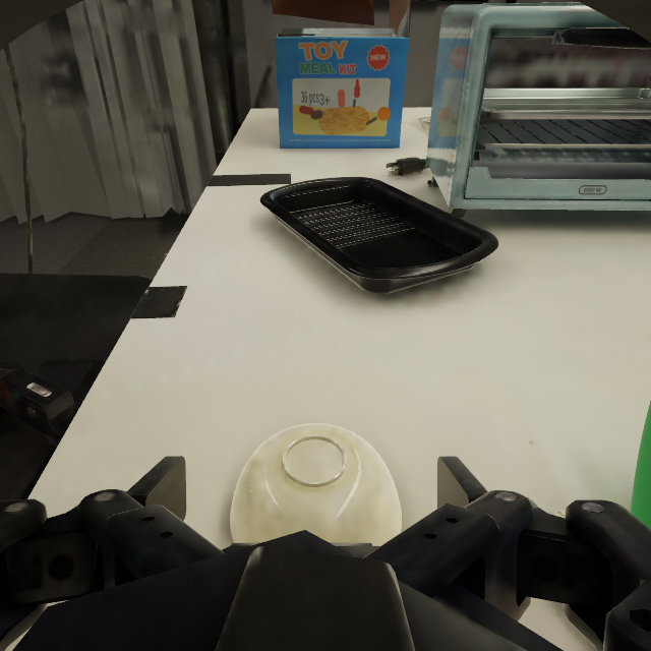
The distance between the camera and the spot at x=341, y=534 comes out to 196 millimeters.
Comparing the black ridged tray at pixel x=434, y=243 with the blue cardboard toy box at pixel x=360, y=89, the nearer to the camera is the black ridged tray.
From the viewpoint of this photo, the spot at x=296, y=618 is 35 millimeters away.
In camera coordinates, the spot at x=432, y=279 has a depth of 423 millimeters.
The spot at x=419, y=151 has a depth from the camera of 798 millimeters.
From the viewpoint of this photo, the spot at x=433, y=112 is 599 millimeters away.
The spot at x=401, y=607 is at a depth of 39 millimeters.
